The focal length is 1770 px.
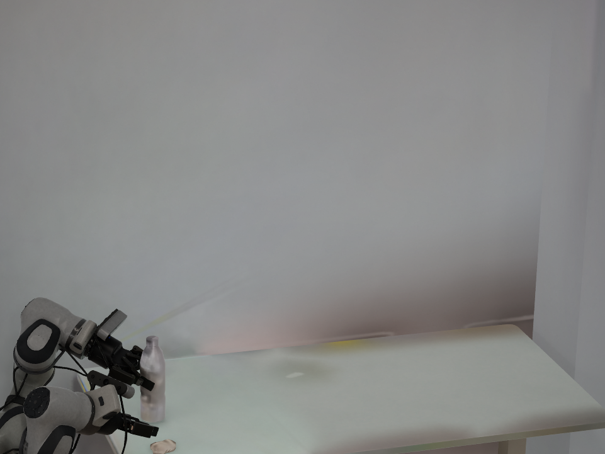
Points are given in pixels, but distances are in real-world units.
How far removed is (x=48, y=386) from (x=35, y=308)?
0.485 metres

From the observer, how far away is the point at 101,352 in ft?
13.658

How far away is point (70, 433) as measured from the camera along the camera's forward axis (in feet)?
12.352

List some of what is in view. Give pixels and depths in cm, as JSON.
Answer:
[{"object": "bottle", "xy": [152, 363], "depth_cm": 416.4}]

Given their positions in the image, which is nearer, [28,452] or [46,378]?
[28,452]

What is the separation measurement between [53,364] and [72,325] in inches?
4.06

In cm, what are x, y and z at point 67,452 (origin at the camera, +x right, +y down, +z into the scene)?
(-50.3, 48.1, 377.5)

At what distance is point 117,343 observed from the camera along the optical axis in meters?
4.203

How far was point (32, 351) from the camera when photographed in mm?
4137

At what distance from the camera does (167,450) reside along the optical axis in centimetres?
408.8

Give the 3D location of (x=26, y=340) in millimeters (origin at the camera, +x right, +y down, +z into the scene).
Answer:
(-648, 267, 4144)

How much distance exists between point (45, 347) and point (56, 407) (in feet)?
1.417

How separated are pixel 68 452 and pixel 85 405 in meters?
0.107

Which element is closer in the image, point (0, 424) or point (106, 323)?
point (0, 424)

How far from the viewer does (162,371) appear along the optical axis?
418.4 centimetres

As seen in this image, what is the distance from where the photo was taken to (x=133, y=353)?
13.968 ft

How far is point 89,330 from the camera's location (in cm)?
414.7
